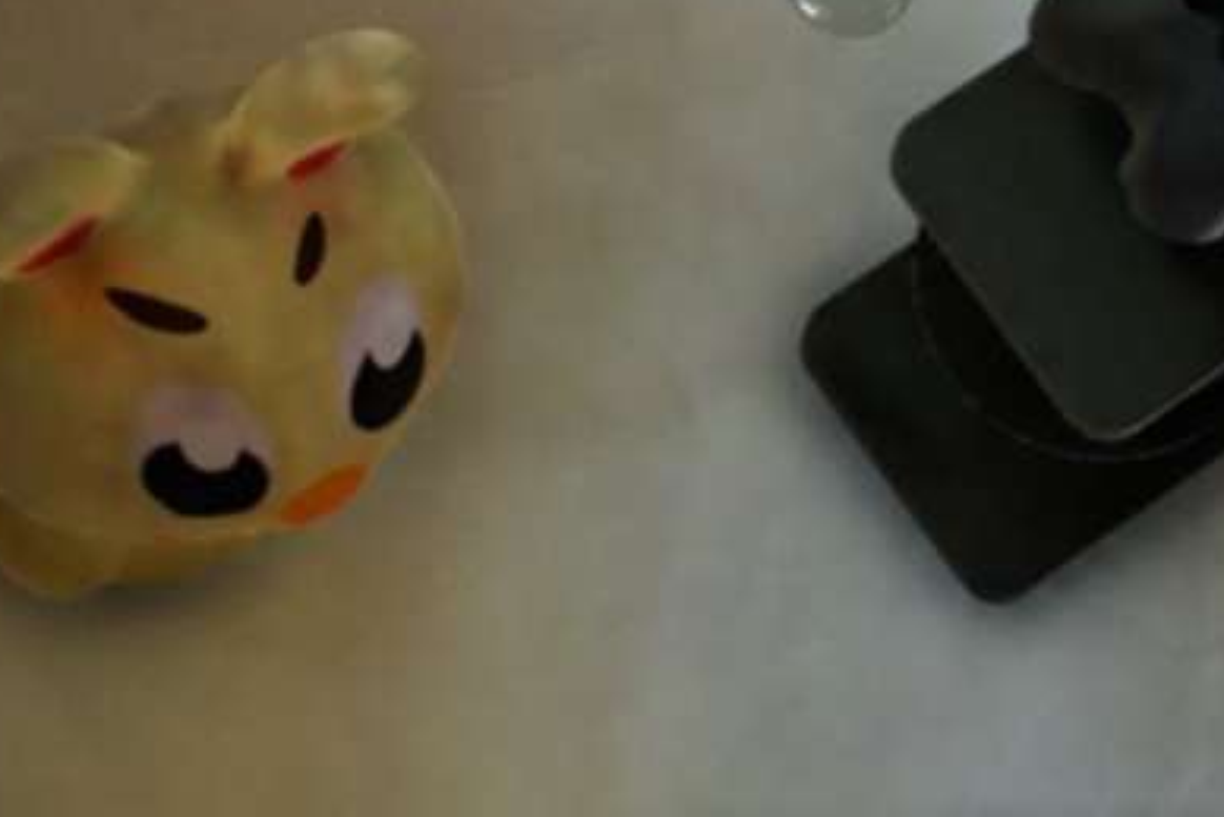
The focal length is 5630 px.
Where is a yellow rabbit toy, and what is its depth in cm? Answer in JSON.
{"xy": [228, 345], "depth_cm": 63.1}
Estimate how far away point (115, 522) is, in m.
0.65
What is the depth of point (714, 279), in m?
0.75
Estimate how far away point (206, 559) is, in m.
0.71
